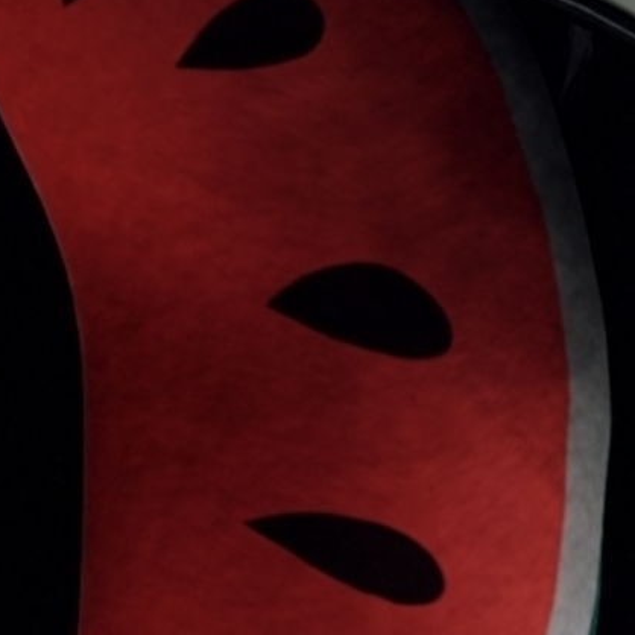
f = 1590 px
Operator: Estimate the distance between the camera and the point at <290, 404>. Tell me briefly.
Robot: Roughly 0.130 m from the viewpoint.
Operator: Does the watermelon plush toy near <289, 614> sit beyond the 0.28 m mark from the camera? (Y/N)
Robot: N
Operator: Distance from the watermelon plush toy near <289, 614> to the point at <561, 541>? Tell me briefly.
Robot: It's about 0.025 m.
